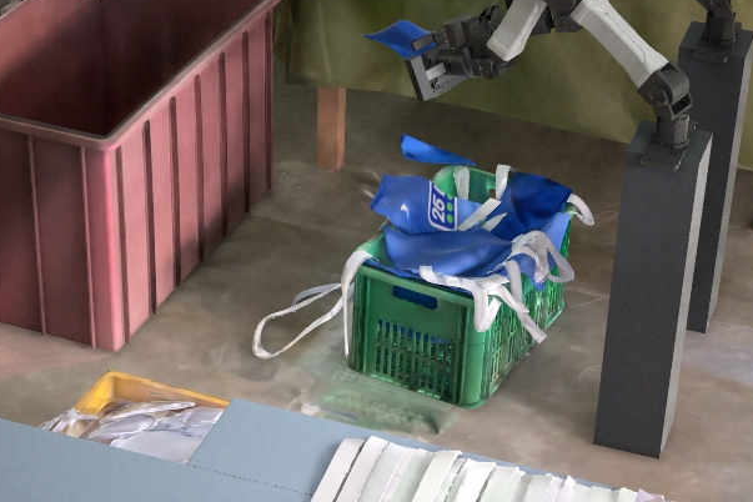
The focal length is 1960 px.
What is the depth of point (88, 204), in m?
4.123
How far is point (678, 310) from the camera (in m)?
3.857
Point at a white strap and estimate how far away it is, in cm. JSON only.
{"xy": [256, 351], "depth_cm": 430.1}
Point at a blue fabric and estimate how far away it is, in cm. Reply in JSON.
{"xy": [558, 225], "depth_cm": 430.0}
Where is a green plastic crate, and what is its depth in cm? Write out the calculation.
Pixel: (451, 306)
Endpoints: (352, 320), (519, 360)
Span in the image = √((519 - 352)² + (360 - 320)²) = 172 px
Actual span ≈ 39.1 cm
Distance from the camera = focal length × actual span / span in the image = 1960 × 39.1 / 172 = 445.6 cm
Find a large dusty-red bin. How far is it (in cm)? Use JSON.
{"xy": [85, 240], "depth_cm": 416.0}
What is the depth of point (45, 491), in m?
2.634
